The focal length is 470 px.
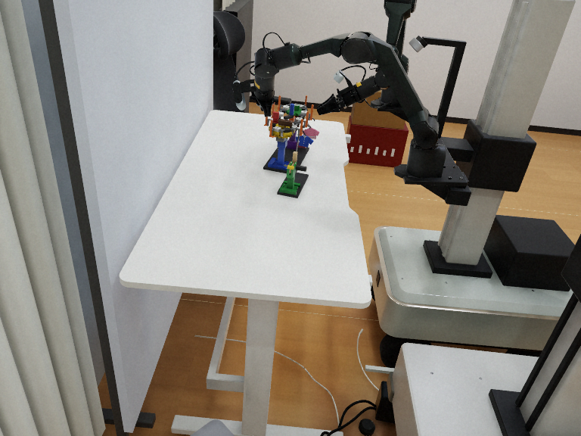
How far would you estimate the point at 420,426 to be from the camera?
1.192 meters

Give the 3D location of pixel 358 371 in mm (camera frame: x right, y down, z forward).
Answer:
(269, 603, 1838)

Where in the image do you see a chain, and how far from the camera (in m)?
(302, 113), 1.649 m

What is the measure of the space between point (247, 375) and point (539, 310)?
1.041 m

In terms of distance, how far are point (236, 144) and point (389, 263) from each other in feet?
2.440

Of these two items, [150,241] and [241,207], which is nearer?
[150,241]

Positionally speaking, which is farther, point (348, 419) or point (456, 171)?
point (348, 419)

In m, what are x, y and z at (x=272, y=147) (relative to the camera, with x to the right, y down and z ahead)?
(-0.068, -0.271, 1.791)

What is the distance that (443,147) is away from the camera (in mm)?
1245

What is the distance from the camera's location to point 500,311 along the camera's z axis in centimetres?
163.3

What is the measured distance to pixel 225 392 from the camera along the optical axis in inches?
66.99

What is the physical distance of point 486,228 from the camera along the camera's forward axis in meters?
1.665

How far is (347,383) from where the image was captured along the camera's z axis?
178.3 cm

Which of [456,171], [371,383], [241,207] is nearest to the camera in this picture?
[456,171]

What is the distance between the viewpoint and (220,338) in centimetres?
154.2

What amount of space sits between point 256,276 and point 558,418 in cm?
79.5

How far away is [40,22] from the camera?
1087 millimetres

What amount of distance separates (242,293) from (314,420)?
31.50 inches
